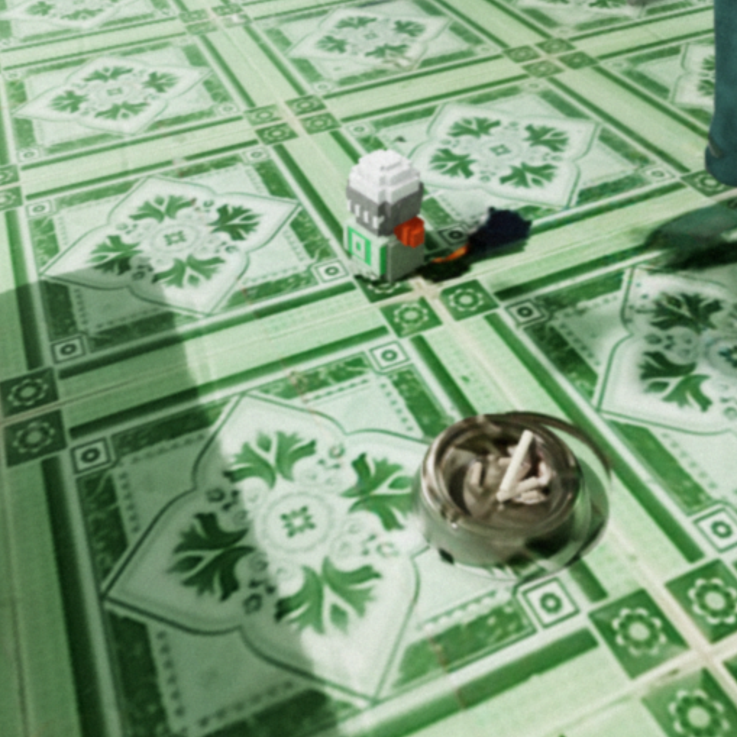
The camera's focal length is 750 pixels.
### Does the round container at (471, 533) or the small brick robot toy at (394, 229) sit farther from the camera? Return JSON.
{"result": "small brick robot toy"}

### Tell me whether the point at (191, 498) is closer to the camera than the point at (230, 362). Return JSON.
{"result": true}

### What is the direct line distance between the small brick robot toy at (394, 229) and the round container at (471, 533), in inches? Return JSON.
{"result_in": 9.7}

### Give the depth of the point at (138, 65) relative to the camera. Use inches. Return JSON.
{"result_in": 34.0}

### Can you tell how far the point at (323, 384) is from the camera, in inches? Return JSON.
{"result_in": 19.6}

